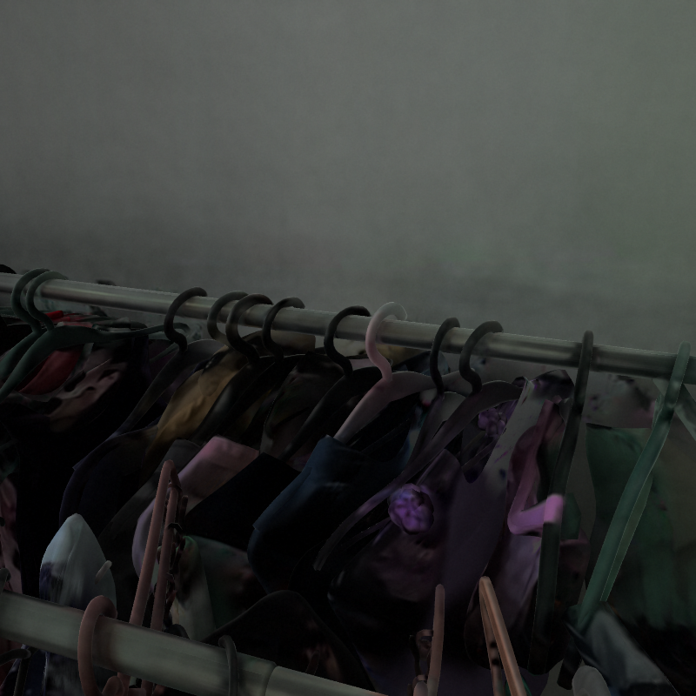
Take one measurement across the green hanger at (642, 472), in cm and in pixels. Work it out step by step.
Actual span ≈ 21.7 cm
Edges: (593, 608), (690, 343)
Apparent span = √((690 − 593)² + (608 − 343)²) = 282 px
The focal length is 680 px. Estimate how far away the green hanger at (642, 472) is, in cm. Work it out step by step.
Distance from the camera = focal length × actual span ÷ apparent span = 680 × 21.7 ÷ 282 = 52.3 cm
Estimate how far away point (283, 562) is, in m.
0.59
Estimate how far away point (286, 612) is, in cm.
46.4
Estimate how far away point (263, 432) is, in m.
0.68
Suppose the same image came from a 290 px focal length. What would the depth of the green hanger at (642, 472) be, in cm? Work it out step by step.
Distance from the camera = focal length × actual span ÷ apparent span = 290 × 21.7 ÷ 282 = 22.3 cm
